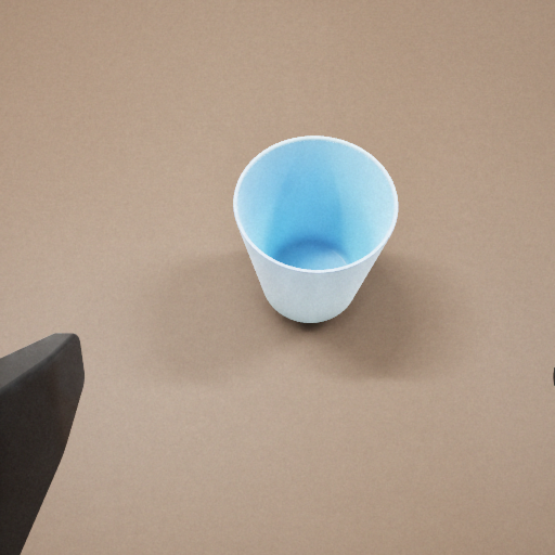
Measured from the camera, the light blue cup seen at [320, 236] is 35.6 cm away.
The depth of the surface at [145, 190] is 38.3 cm.
From the viewpoint of this photo, the surface at [275, 319] is 34.2 cm away.
Looking through the camera, the surface at [510, 347] is about 33.4 cm away.
By my estimate, the surface at [543, 497] is 29.9 cm from the camera.
The surface at [256, 382] is at a depth of 32.5 cm.
The distance separating the light blue cup seen at [320, 236] and the surface at [145, 190] is roughly 11.7 cm.
